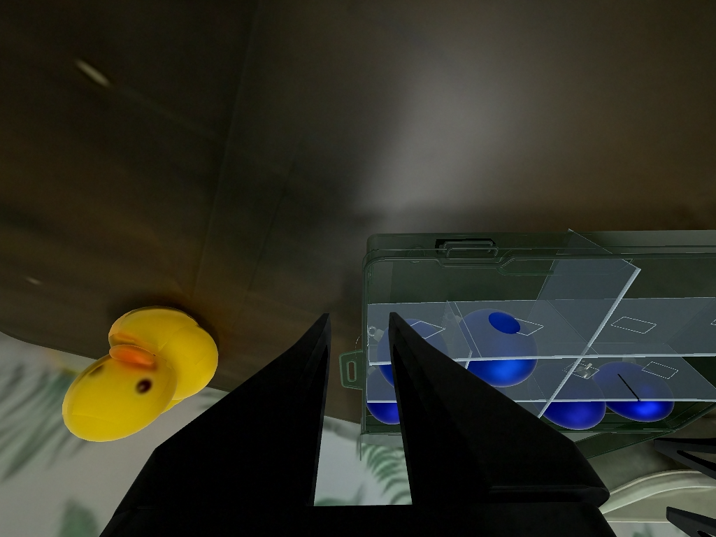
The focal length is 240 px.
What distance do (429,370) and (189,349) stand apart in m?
0.198

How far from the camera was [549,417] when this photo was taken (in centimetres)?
21.5

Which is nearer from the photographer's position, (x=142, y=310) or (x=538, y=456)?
(x=538, y=456)

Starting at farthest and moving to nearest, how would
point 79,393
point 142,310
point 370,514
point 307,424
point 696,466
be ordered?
point 696,466, point 142,310, point 79,393, point 307,424, point 370,514

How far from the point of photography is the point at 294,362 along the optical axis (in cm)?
6.7

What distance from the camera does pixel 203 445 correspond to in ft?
0.133

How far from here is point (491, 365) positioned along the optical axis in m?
0.160

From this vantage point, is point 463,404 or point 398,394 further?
point 398,394

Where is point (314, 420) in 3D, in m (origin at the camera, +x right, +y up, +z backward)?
(-0.016, -0.055, -0.086)

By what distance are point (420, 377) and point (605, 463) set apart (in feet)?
1.475

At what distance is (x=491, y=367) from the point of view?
160 millimetres

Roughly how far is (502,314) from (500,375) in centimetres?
4.2

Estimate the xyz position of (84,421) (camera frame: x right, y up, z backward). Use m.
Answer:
(-0.162, -0.091, -0.142)

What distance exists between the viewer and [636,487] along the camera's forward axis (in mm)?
269

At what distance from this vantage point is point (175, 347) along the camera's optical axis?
181mm

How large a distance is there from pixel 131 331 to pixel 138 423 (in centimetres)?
6.2

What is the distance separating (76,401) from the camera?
0.143m
